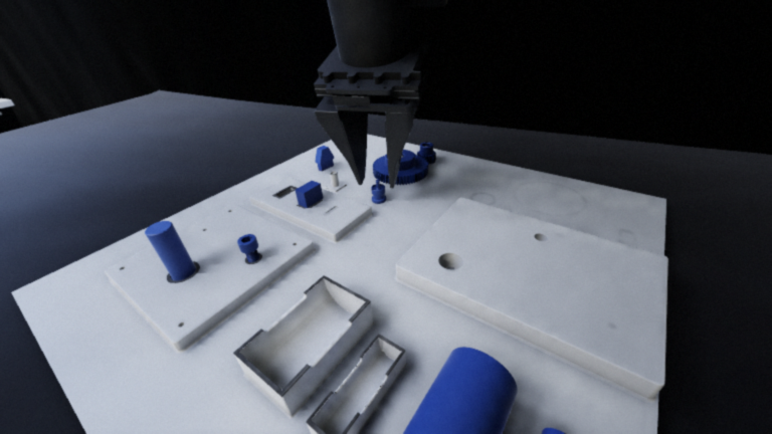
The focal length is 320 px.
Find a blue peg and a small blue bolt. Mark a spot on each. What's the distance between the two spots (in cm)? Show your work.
Blue peg: pixel (178, 262), depth ≈ 22.1 cm
Small blue bolt: pixel (251, 252), depth ≈ 23.4 cm
Difference in the image plane ≈ 4.5 cm
Depth difference = 23.4 − 22.1 = 1.3 cm
Total distance = √(difference in the image plane² + depth difference²) = √(4.5² + 1.3²) = 4.7 cm
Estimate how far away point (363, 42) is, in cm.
22.3
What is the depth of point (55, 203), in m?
0.36
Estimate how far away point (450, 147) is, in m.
0.43
